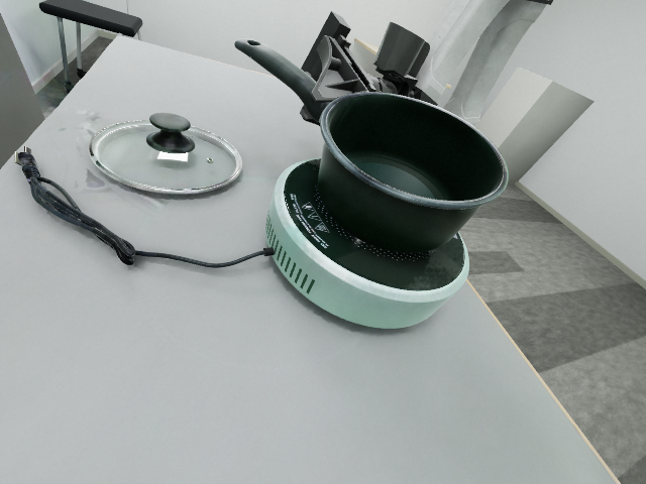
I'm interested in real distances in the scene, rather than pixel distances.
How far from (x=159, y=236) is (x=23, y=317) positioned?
122mm

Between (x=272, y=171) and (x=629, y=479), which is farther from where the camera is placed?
(x=629, y=479)

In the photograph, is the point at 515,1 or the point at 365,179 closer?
the point at 365,179

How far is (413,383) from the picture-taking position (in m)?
0.27

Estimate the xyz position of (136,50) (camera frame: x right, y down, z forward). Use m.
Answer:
(-0.462, -0.475, 0.652)

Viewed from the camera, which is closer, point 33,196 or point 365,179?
point 365,179

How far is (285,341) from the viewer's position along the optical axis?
25.6 cm

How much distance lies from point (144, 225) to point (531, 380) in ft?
1.62

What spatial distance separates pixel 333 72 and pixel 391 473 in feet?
1.39

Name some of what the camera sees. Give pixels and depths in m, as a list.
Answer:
- dark soup pot (415,167): 0.370 m
- clear glass pot lid (179,150): 0.366 m

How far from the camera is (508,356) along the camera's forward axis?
33.4 centimetres

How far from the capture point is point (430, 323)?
332 millimetres

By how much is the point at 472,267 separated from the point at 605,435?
38.97 inches

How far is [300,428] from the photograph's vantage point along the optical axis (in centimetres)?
21.1

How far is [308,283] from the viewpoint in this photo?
26.2 cm

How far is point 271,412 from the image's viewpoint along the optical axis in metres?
0.21

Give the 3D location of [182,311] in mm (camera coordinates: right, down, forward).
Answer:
(-132, 65, 246)

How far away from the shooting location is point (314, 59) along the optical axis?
0.40 metres
